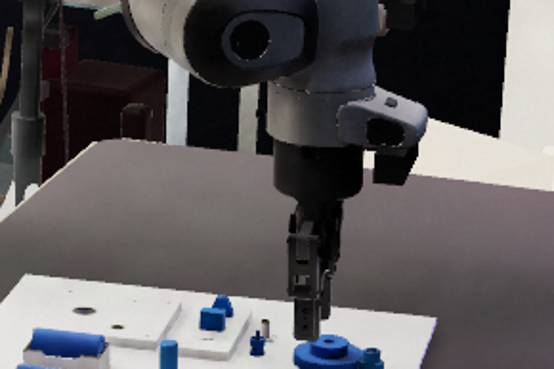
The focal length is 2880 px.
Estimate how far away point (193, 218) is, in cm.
286.3
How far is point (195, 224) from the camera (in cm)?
284.6
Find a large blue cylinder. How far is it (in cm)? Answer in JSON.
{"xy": [54, 347], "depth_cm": 242.1}
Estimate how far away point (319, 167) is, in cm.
235.6
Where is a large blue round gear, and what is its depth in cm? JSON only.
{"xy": [319, 364], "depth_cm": 245.7}
